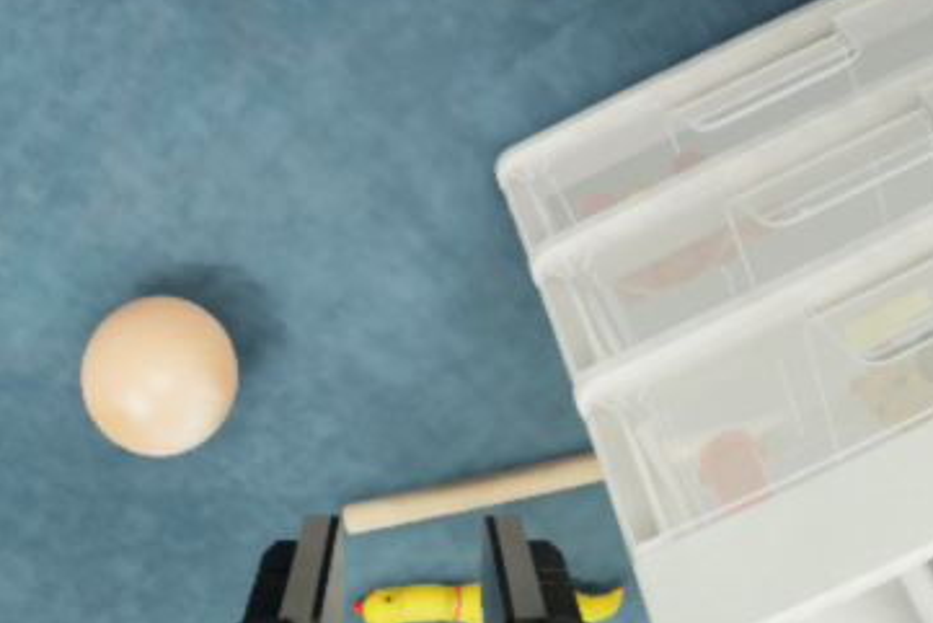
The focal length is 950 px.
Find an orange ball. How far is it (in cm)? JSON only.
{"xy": [148, 378], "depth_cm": 33.3}
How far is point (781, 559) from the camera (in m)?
0.19
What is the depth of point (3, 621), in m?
0.52
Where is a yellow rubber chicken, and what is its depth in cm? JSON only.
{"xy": [440, 603], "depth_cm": 51.8}
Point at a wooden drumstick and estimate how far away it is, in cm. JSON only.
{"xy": [453, 502], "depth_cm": 46.5}
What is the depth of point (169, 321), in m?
0.34
